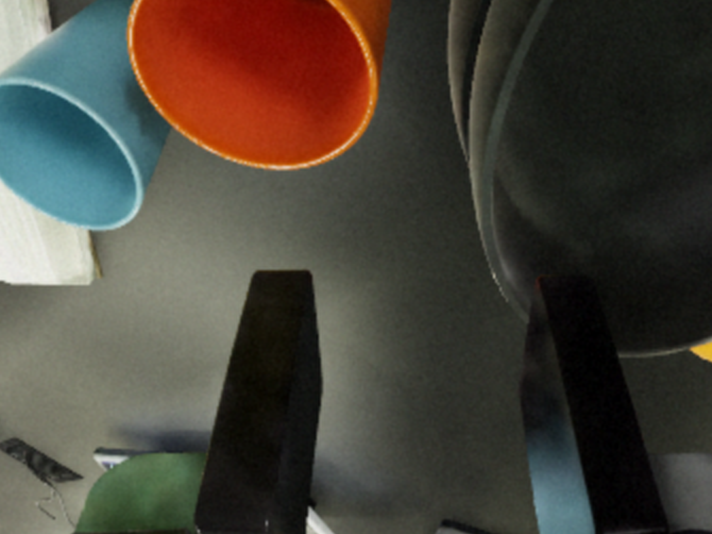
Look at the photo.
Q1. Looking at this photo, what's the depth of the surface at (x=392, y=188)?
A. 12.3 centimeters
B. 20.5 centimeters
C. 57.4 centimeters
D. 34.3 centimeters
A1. D

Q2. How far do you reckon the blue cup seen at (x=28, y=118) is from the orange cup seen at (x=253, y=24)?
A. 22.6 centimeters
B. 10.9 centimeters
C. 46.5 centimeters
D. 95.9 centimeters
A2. B

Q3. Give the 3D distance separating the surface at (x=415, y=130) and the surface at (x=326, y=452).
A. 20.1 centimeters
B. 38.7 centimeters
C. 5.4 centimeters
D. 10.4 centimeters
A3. B

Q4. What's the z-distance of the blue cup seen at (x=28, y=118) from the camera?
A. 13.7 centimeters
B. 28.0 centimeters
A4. B

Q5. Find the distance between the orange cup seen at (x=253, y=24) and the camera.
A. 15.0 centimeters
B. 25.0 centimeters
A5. B

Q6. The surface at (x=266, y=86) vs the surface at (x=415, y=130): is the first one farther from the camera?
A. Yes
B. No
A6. B

